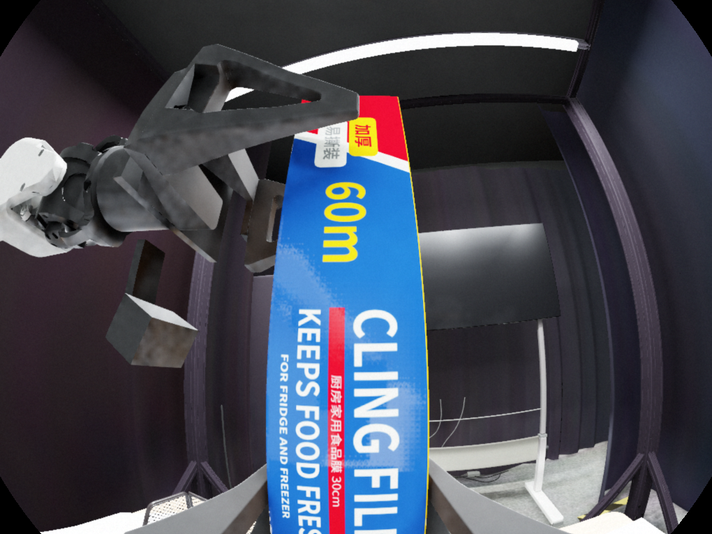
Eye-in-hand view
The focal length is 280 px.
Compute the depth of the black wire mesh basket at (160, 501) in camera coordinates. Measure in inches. 5.7 inches.
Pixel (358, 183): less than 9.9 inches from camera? Yes.
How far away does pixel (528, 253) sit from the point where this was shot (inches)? 55.5 inches.
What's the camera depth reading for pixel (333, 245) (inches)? 3.8 inches.
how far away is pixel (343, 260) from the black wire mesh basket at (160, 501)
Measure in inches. 10.6 inches.
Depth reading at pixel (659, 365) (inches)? 24.1 inches.
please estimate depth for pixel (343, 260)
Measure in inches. 3.7 inches.
